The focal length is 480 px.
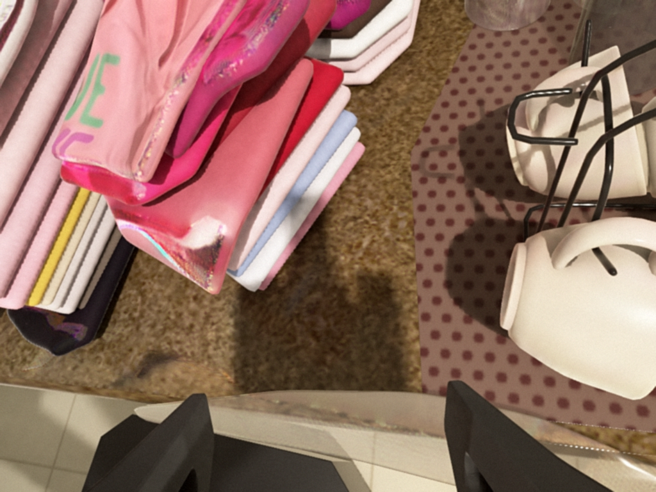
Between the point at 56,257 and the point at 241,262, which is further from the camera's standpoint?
the point at 56,257

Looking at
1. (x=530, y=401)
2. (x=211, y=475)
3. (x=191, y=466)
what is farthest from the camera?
(x=211, y=475)

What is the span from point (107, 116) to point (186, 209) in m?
0.069

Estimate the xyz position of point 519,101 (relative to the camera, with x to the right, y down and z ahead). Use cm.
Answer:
(7.8, -5.9, 19.6)

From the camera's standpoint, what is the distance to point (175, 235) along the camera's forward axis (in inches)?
10.55

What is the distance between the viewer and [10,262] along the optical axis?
307 mm

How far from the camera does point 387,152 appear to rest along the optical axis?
0.408 m

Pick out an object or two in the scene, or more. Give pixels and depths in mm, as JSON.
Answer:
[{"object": "black wire cup rack", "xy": [610, 139], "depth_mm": 180}, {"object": "coral vest", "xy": [137, 81], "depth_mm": 248}]

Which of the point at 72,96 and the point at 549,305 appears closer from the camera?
the point at 549,305

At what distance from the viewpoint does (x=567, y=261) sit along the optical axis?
199 mm

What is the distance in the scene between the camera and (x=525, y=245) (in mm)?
230

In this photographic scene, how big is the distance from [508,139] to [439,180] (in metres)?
0.112

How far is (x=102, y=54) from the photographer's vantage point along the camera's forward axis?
0.283 meters

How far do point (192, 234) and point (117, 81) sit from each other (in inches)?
3.82

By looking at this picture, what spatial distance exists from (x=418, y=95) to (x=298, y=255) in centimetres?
17.7

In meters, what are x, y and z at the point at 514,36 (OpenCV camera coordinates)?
(0.164, -0.184, 0.423)

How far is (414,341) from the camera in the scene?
0.338 metres

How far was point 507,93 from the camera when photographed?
402mm
